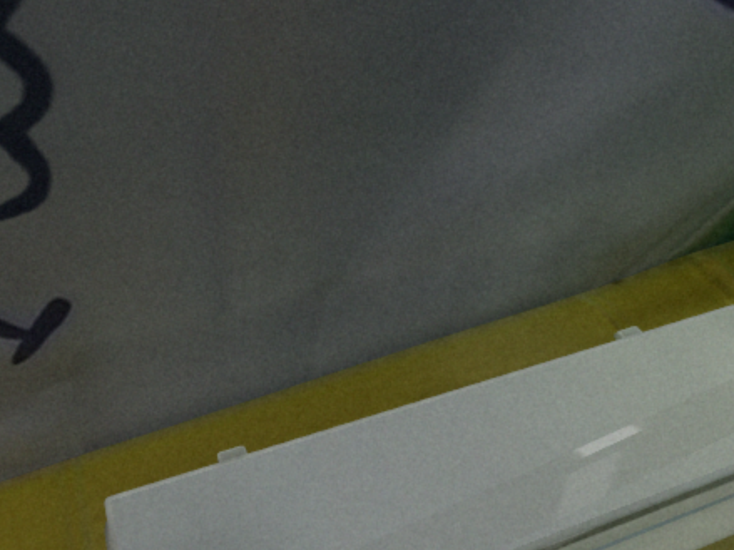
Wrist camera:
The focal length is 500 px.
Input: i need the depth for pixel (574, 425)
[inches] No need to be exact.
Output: 10
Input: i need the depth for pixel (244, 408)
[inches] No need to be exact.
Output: 12
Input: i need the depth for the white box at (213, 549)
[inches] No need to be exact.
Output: 7
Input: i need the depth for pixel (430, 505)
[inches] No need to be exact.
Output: 8
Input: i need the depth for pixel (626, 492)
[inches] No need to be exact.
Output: 9
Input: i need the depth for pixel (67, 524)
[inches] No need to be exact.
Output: 9
